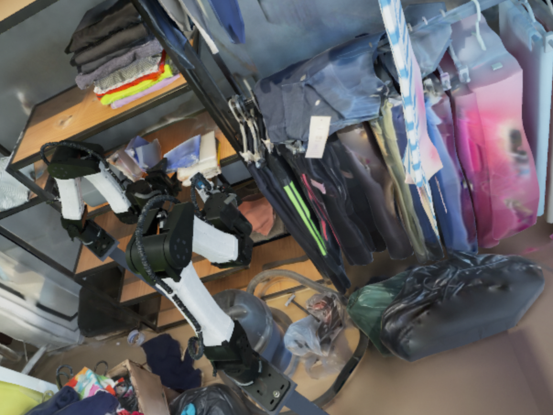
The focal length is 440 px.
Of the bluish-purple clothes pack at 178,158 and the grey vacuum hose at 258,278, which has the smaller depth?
The bluish-purple clothes pack.

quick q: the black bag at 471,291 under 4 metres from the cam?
Yes.

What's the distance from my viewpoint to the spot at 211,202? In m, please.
0.94 metres.

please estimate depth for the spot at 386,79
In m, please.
1.20 metres.

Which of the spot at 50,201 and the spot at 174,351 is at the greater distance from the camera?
The spot at 174,351.

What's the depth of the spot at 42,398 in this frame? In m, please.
1.64 metres.

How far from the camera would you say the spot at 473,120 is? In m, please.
1.19 metres.

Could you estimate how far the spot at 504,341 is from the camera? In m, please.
1.63 metres.

